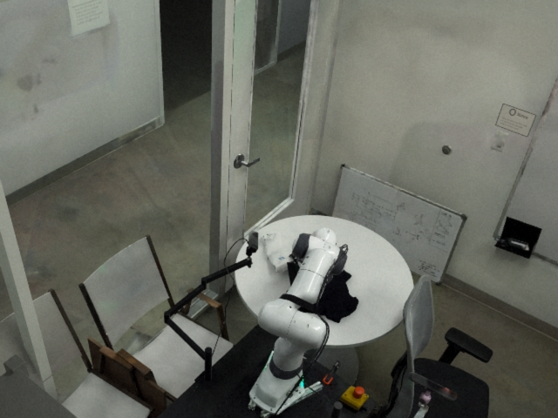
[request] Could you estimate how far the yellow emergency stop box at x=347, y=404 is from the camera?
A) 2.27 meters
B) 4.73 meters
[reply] A)
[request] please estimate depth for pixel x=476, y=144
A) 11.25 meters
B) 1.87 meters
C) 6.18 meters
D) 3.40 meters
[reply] D)
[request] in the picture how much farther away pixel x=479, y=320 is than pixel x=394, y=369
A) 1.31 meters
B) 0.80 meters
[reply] B)
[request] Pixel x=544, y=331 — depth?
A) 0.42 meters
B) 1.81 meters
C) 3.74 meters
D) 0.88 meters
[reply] C)
